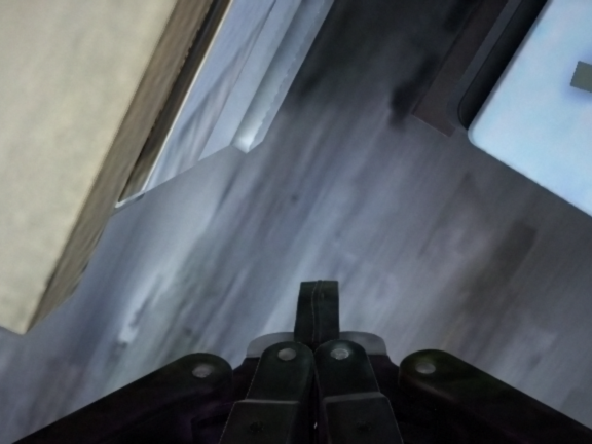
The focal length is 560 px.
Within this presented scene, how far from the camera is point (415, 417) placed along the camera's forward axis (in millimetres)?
120

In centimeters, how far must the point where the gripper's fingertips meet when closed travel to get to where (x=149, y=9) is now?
9.7

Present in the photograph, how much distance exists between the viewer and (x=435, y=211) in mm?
1026

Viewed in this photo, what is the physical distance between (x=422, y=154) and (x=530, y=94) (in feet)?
2.437

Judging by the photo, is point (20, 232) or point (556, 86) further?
point (556, 86)

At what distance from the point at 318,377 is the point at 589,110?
22.8 cm

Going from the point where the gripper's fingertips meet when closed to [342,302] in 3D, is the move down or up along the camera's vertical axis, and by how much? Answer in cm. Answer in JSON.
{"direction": "down", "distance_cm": 12.7}

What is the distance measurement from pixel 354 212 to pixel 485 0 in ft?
1.359

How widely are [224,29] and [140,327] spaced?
941 millimetres

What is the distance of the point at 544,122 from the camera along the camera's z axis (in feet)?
0.905

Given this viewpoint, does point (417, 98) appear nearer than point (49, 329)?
Yes

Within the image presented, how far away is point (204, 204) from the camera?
3.415ft

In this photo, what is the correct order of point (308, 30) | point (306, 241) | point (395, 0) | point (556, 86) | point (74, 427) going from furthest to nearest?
point (306, 241), point (395, 0), point (308, 30), point (556, 86), point (74, 427)

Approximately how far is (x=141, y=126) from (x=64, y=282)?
5.6cm

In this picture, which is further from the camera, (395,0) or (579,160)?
(395,0)

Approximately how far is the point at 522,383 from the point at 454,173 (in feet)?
1.473

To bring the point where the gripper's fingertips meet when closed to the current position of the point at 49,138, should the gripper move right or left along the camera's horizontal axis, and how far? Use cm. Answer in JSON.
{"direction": "left", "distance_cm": 7.6}

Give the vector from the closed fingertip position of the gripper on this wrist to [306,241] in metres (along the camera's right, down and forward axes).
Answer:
(0.013, 0.009, 0.874)

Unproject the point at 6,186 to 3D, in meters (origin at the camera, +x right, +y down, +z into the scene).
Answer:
(-0.082, -0.010, 0.166)

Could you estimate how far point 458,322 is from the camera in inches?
42.17

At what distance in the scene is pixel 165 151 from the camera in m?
0.251

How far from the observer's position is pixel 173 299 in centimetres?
108.3

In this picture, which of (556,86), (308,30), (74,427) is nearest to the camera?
(74,427)

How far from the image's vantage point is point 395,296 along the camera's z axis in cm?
106.5

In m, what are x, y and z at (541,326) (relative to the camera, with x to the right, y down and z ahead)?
(0.476, 0.203, 1.066)

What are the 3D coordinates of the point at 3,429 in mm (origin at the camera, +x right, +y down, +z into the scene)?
(-575, 409, 1155)

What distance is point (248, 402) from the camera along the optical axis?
0.349ft
